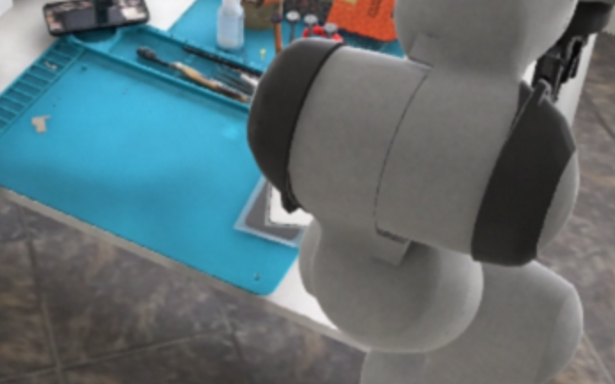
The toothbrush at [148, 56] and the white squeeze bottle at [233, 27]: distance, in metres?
Approximately 0.13 meters.
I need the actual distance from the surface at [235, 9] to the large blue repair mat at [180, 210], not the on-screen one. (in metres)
That's roughly 0.34 meters.
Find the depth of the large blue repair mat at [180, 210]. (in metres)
It's 1.67 meters away.
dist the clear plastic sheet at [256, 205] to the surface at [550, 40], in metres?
Roughly 0.82 meters.
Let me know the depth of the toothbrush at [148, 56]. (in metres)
It's roughly 1.87 meters from the lens.
